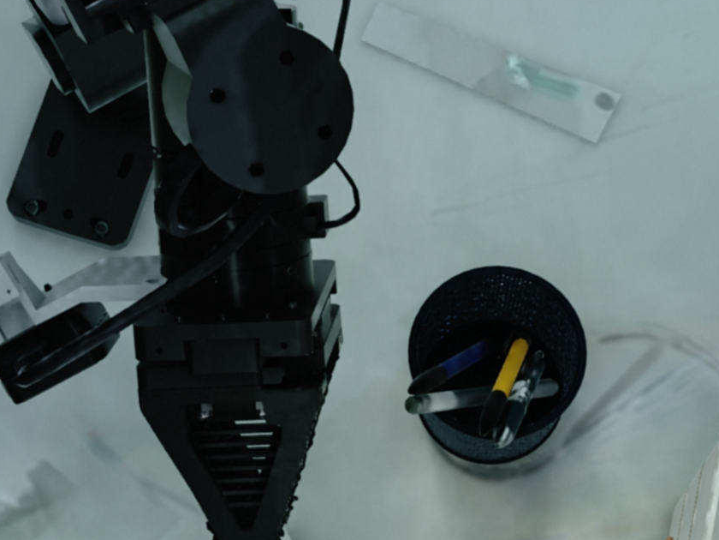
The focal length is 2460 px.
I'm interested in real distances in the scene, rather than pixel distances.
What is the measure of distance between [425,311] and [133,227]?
0.613ft

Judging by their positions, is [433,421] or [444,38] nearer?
[433,421]

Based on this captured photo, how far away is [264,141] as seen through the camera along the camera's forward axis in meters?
0.82

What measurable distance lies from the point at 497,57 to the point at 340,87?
53.9 cm

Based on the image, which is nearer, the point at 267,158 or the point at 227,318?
the point at 267,158

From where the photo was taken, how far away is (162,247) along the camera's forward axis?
0.91 metres

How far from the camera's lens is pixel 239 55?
2.656 ft

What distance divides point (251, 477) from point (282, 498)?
1.4 centimetres

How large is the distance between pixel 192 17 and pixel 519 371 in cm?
53.5

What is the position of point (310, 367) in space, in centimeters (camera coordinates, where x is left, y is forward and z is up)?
(1.8, 90.4, -3.6)

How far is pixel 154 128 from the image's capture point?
0.90 metres

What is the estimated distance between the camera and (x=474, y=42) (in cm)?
135.2

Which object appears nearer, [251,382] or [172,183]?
[172,183]

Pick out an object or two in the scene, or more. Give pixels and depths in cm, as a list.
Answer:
- blue pen (434, 380): 119.8 cm
- translucent flat strip (420, 36): 135.3 cm

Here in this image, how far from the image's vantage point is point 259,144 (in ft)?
2.68

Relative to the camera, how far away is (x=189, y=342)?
2.893ft

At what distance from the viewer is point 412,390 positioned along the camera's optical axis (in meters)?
1.18

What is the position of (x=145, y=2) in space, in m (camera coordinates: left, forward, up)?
(0.075, 0.858, 0.093)
